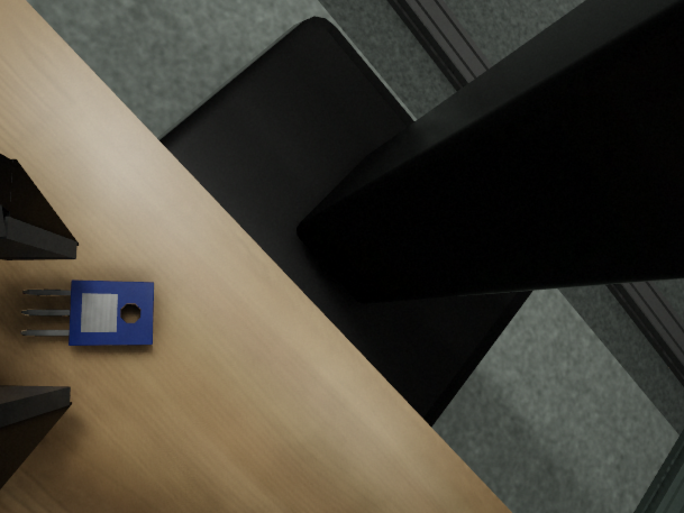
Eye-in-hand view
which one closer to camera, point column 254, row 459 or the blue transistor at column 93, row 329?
the blue transistor at column 93, row 329
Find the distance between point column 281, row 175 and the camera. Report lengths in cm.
62.5 centimeters
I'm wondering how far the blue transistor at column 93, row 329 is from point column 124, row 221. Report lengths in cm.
4.9 centimeters
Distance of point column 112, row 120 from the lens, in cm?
19.0 centimeters
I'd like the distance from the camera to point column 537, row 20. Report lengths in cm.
120.9 centimeters
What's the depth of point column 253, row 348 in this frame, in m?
0.204 meters
